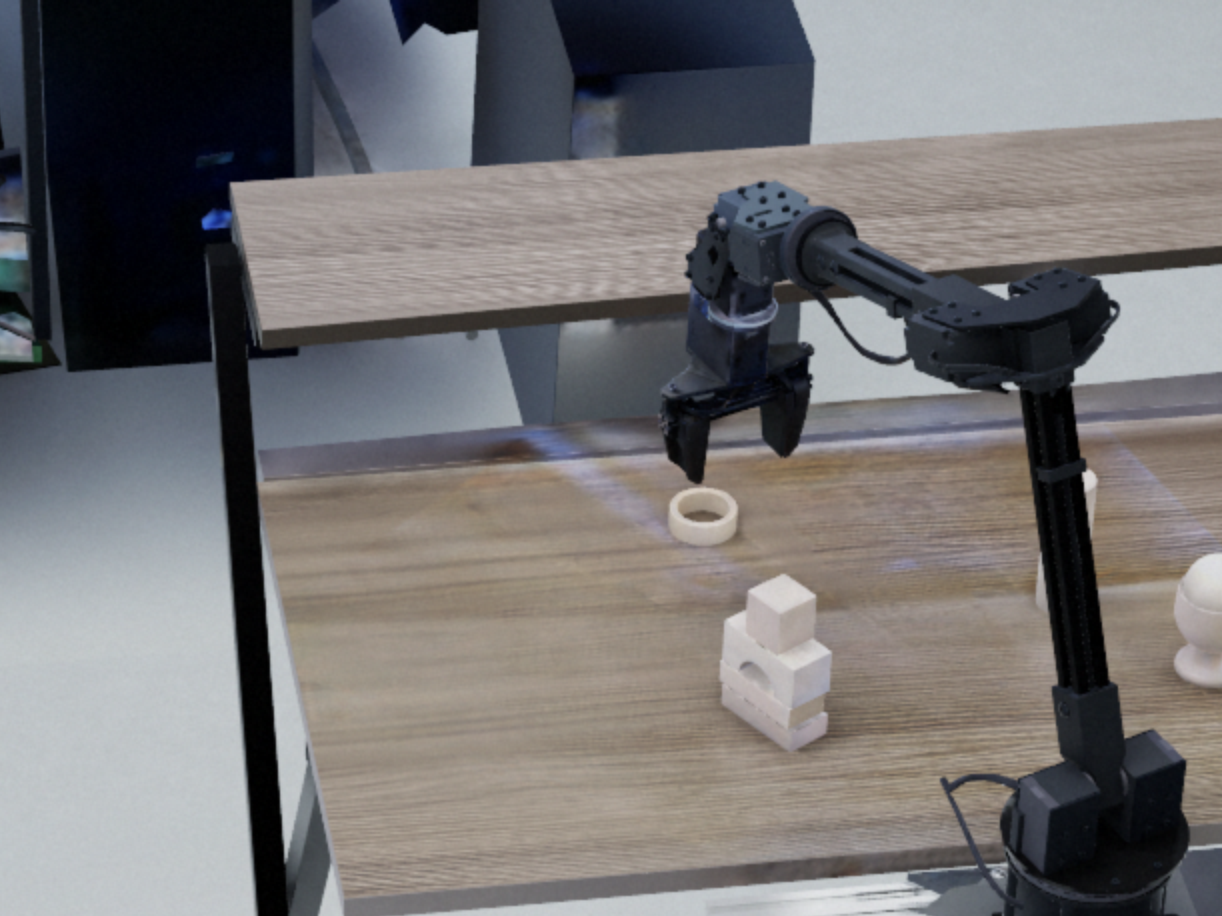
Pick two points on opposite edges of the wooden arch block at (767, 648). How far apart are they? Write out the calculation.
Real span ≈ 7.1 cm
Endpoints: (728, 619), (826, 691)
Apparent span = sqrt((826 - 728)^2 + (691 - 619)^2) = 122 px
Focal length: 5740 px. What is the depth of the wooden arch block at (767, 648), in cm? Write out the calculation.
Distance = focal length * real span / apparent span = 5740 * 7.1 / 122 = 334.0 cm
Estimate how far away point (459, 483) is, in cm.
355.1
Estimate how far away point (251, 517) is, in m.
3.531
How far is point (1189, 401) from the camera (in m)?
3.632
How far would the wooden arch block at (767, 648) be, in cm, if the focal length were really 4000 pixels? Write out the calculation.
Distance = focal length * real span / apparent span = 4000 * 7.1 / 122 = 232.8 cm
